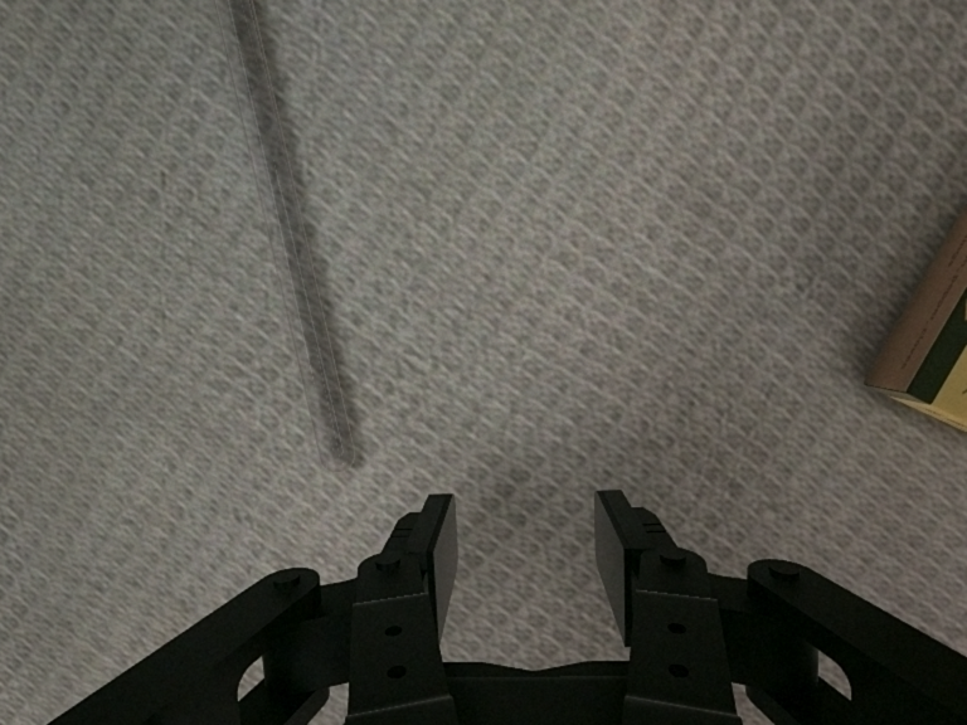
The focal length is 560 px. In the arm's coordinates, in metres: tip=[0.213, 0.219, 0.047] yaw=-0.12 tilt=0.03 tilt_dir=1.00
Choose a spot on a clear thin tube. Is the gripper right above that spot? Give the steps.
Clear thin tube: at (271, 175)
Where the gripper would land: (519, 460)
Offset right in the picture ≈ -0.084 m
Offset up in the picture ≈ 0.110 m
Picture right, in the arm's axes = (cos(yaw), sin(yaw)) = (cos(-0.12), sin(-0.12)) = (0.993, -0.120)
Picture up, in the arm's axes = (-sin(yaw), cos(yaw)) = (0.120, 0.993)
Move = offset right * picture right + offset up * picture up = -0.084 * (0.993, -0.120) + 0.110 * (0.120, 0.993) = (-0.070, 0.119) m
New position = tip + move = (0.213, 0.219) + (-0.070, 0.119) = (0.143, 0.338) m
Distance to move = sqrt((-0.070)^2 + 0.119^2) = 0.138 m
Lined up (within 0.02 m)? 0.138 >= 0.02, so no
